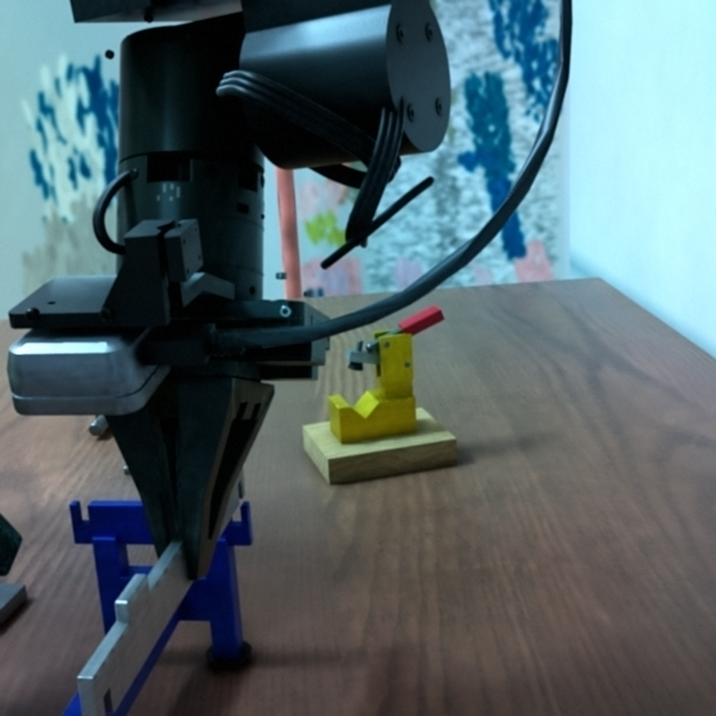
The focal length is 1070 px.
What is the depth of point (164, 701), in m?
0.47
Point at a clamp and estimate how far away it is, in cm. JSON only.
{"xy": [381, 419], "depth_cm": 72.0}
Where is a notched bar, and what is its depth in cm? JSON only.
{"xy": [104, 693], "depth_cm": 32.0}
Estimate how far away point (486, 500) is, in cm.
66.1
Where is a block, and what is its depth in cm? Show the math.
Location: (405, 454)
Opposite edges: (309, 455), (451, 434)
Size in the image = √((451 − 309)² + (455 − 434)²) = 144 px
Physical size ≈ 9.9 cm
Distance from the camera = focal length × physical size ÷ size in the image = 1070 × 9.9 ÷ 144 = 73.6 cm
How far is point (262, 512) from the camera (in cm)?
66.3
